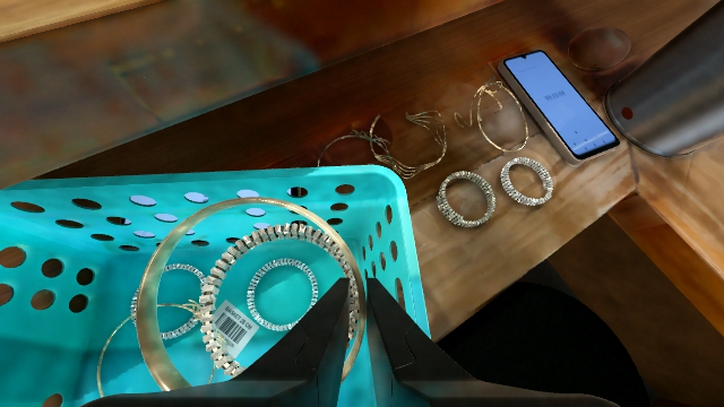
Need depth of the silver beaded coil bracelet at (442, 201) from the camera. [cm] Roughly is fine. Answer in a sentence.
The camera is 30 cm from the silver beaded coil bracelet at (442, 201).
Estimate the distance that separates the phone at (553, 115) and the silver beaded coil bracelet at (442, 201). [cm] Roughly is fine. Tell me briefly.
approx 21 cm
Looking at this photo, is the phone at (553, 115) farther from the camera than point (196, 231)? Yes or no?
yes
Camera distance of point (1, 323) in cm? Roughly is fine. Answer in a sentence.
It's roughly 18 cm from the lens.
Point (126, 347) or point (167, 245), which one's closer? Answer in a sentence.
Point (167, 245) sits closer.
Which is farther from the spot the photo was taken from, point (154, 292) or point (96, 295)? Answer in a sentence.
I think point (96, 295).
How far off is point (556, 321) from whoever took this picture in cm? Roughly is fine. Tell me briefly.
50 cm, roughly.
